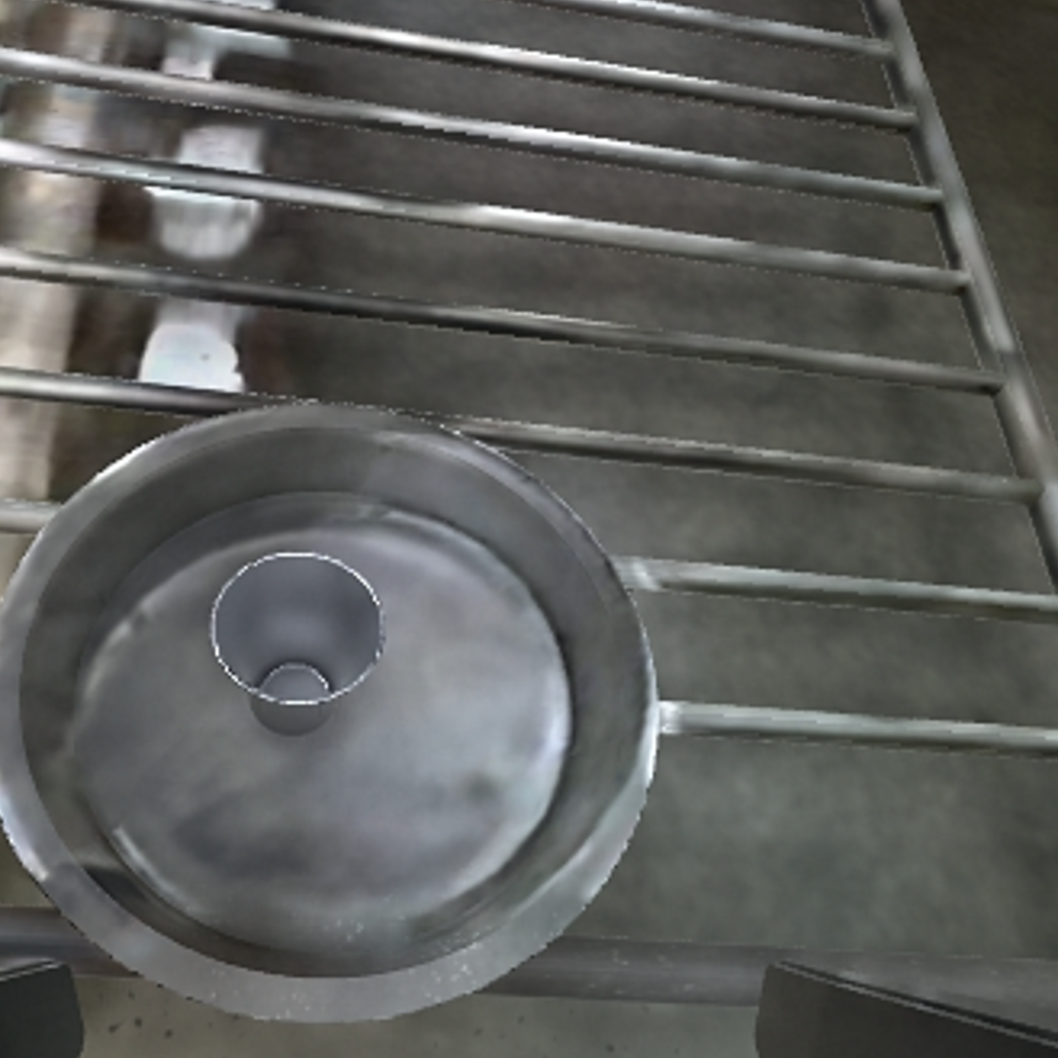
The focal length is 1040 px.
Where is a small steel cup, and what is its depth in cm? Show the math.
Pixel: (281, 625)
Opposite edges: (235, 678), (372, 589)
Size in the image = √((372 - 235)² + (678 - 589)²) = 163 px
Actual size ≈ 6.1 cm
Distance = focal length × actual size / size in the image = 1040 × 6.1 / 163 = 38.9 cm
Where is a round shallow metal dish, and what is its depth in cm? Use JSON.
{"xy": [172, 860], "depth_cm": 40.3}
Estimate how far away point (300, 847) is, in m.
0.41
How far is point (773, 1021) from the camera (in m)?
0.11
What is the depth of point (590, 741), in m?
0.44
